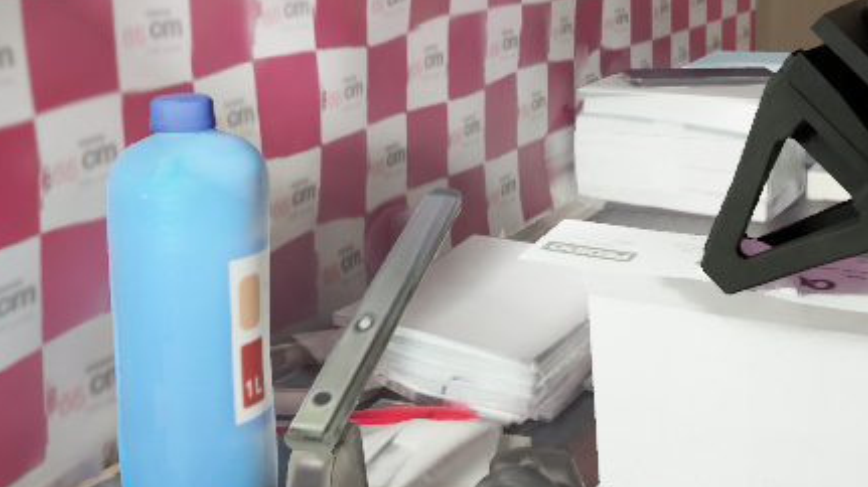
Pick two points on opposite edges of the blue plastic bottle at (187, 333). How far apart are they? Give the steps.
True size: about 7.6 cm
Opposite edges: (113, 335), (269, 331)
Size in pixels = sqrt((269 - 113)^2 + (335 - 331)^2) = 156 px
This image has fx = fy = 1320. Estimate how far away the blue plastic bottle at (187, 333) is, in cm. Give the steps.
Depth = focal length * true size / size in pixels = 1320 * 7.6 / 156 = 64.3 cm
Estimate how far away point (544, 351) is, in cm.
81.9
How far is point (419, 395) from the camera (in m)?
0.81
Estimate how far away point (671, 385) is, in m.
0.56
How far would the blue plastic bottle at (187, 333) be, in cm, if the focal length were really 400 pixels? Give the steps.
Depth = focal length * true size / size in pixels = 400 * 7.6 / 156 = 19.5 cm
